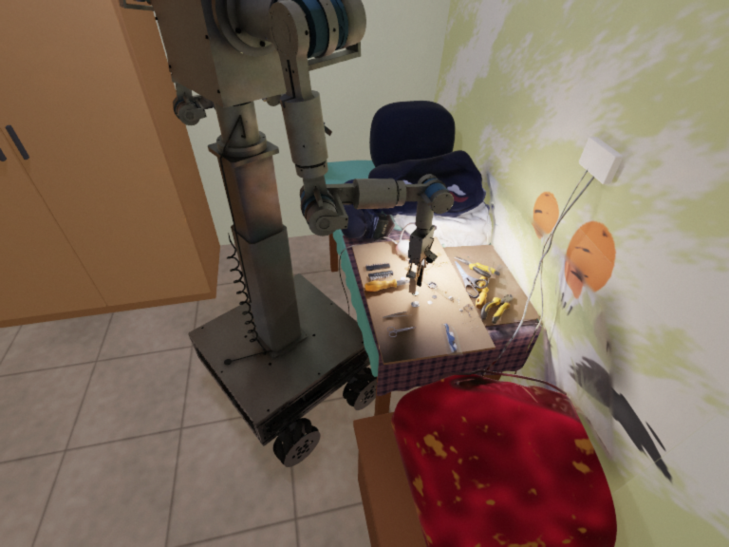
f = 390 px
### Does the camera see the surface at <271, 339> from a shorter distance than the surface at <490, 471>?
A. No
B. Yes
A

### Depth of the surface at <380, 197> from the viewer?
A. 36.2 in
B. 106.4 in
C. 62.0 in
D. 21.1 in
A

### How far does the surface at <452, 307> lie from the point of view of this shot?
A. 49.5 in
B. 78.1 in
C. 123.1 in
A

### Does the surface at <530, 456> fall at a range of less than 70 in from the camera?
A. No
B. Yes
B

### dist the surface at <452, 307> to the surface at <530, 456>?
A. 9.0 in
B. 18.7 in
B

### Camera-to-surface at <230, 192> range?
A. 46.1 in
B. 76.2 in
A

